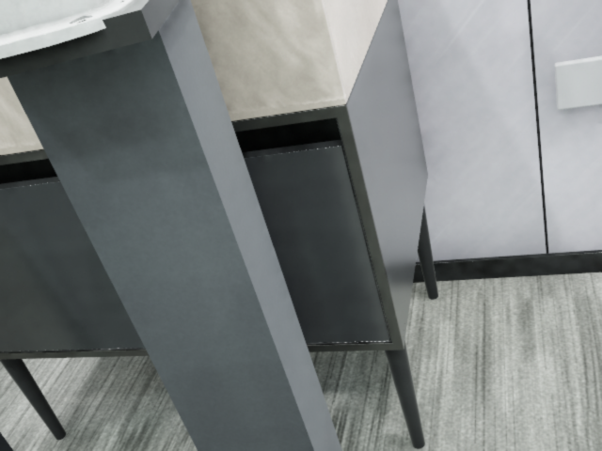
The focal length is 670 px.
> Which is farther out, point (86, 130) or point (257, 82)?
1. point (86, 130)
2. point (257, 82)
2
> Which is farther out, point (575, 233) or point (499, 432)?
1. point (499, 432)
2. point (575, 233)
2
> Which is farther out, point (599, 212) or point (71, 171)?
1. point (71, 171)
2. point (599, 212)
2
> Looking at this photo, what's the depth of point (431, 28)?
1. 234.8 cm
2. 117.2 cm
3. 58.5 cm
2
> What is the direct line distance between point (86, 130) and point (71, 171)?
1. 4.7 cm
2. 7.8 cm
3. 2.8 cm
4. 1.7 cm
1
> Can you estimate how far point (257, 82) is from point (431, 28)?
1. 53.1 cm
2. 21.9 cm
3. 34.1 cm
1
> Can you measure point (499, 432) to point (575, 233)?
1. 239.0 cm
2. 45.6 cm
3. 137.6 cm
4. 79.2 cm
2
